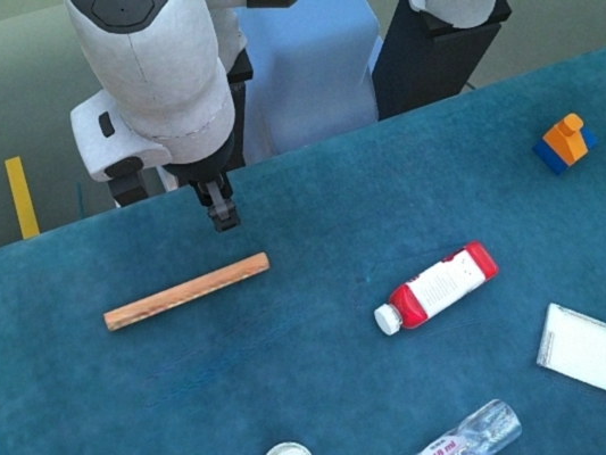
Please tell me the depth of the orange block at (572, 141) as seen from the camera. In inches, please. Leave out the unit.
37.8
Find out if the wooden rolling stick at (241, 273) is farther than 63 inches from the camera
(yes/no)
no
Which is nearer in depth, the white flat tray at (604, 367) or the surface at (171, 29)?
surface at (171, 29)
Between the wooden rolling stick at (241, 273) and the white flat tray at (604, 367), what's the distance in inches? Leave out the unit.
22.0
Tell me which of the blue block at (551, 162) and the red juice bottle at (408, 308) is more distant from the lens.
blue block
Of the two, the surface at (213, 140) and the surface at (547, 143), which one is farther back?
surface at (547, 143)
